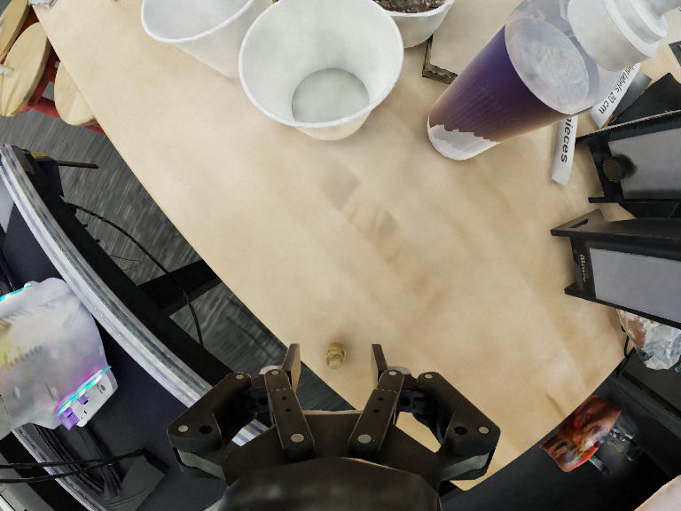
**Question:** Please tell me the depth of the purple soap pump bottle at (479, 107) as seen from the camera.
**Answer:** 122 millimeters

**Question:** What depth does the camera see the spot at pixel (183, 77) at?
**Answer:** 207 millimeters

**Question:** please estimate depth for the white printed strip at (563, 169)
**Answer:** 197 millimeters

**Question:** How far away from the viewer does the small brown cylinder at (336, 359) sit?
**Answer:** 219 millimeters

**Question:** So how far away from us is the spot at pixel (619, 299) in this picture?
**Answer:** 157 millimeters

